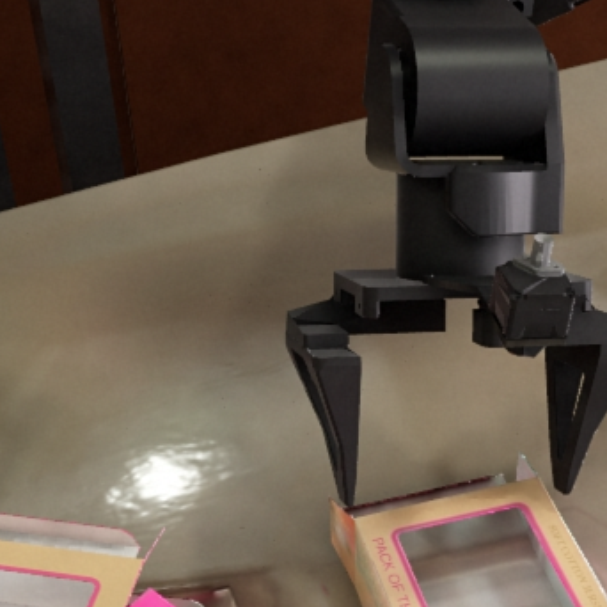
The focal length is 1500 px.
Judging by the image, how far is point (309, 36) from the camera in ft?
6.926

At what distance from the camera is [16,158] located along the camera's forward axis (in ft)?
6.871

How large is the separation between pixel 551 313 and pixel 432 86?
0.379 feet

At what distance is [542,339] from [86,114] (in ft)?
2.394

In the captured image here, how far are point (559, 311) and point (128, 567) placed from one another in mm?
201

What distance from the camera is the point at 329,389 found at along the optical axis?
2.064ft

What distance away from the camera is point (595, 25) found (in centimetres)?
223.3

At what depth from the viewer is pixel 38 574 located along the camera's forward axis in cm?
60.3

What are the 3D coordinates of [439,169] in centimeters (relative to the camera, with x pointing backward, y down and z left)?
(-62.8, -5.6, -5.7)

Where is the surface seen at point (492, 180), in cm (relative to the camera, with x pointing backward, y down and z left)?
(-62.6, -5.1, -7.8)

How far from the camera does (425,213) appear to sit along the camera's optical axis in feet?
2.098

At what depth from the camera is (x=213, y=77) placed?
210.6 centimetres

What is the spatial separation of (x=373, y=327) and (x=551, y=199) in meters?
0.098

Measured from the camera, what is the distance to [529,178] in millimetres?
635

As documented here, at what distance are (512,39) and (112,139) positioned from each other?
0.664 m

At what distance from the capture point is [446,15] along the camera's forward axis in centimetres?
65.2

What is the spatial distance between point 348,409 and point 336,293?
6.6cm

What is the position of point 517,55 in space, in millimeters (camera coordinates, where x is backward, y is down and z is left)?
(-631, -103, -89)
